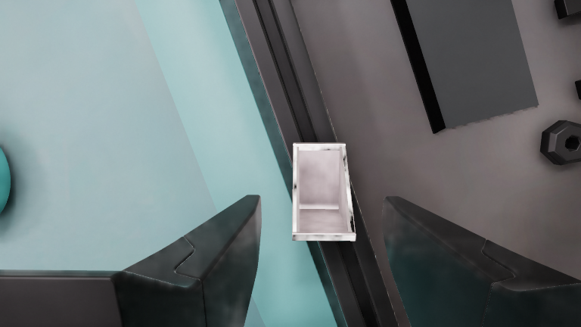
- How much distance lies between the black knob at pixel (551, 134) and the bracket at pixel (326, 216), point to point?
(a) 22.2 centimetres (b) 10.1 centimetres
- b
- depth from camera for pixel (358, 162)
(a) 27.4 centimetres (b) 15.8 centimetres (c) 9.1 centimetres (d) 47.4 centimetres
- b
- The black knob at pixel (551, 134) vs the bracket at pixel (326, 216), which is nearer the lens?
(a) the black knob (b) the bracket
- b
